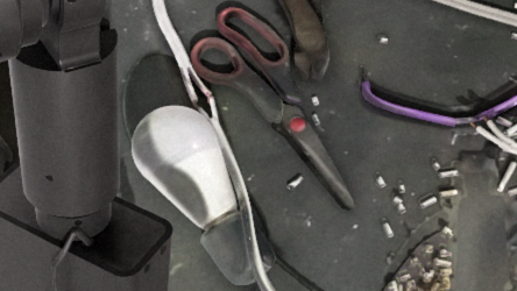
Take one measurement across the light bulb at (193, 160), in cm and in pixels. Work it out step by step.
Real size ≈ 5.5 cm
Edge pixels: (154, 186), (218, 145)
Size in pixels = sqrt((218 - 154)^2 + (186 - 145)^2) = 76 px
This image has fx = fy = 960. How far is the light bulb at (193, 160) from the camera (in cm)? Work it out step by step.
Depth = focal length * real size / size in pixels = 960 * 5.5 / 76 = 69.5 cm
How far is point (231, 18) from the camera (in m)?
0.774
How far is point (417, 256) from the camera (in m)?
0.694
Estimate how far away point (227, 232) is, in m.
0.674
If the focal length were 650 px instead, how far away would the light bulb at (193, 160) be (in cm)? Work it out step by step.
Depth = focal length * real size / size in pixels = 650 * 5.5 / 76 = 47.0 cm
